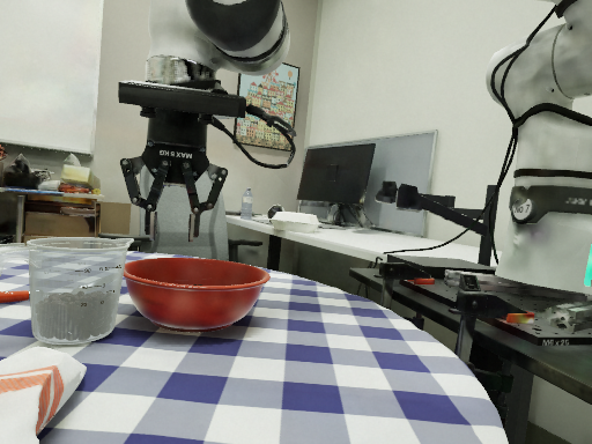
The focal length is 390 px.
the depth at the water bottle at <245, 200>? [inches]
82.9 in.
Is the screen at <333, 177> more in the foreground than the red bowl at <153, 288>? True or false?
False.
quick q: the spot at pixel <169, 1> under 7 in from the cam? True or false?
False.
